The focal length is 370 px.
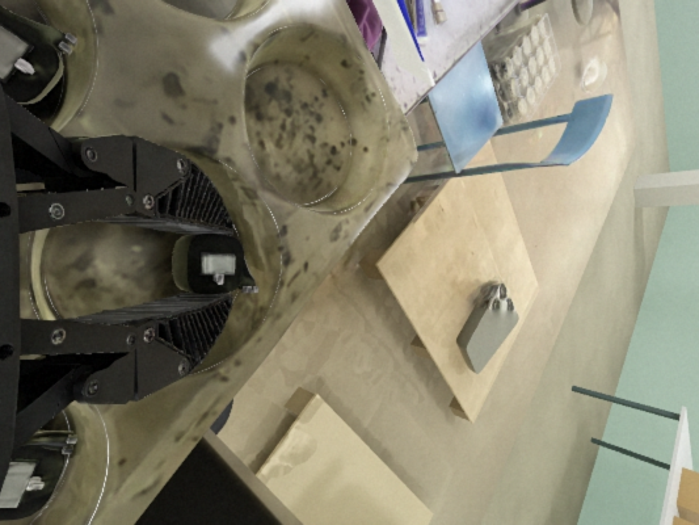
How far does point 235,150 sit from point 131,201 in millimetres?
82

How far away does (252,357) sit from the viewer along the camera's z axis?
0.651 ft

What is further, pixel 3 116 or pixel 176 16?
pixel 176 16

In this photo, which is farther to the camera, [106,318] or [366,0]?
[366,0]

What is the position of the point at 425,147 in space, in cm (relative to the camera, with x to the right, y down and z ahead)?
(32.5, -49.1, 159.1)

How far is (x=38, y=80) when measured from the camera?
0.481 ft

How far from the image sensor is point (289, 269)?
8.26 inches

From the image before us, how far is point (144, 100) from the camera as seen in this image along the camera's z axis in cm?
16.0

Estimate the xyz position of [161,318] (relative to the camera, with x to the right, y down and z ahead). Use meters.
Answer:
(-0.065, 0.019, 0.131)

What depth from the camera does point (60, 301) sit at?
0.173m

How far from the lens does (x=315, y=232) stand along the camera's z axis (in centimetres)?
22.1

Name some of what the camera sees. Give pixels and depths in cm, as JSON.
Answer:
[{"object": "blue metal chair", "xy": [462, 126], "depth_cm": 120.1}, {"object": "blue tube", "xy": [419, 28], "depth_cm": 59.8}]

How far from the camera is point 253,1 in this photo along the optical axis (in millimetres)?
209

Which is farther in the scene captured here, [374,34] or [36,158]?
[374,34]

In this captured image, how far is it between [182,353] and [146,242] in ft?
0.260

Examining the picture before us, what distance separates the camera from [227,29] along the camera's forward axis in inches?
7.15

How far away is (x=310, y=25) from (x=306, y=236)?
0.119 metres

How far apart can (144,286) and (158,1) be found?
5.13 inches
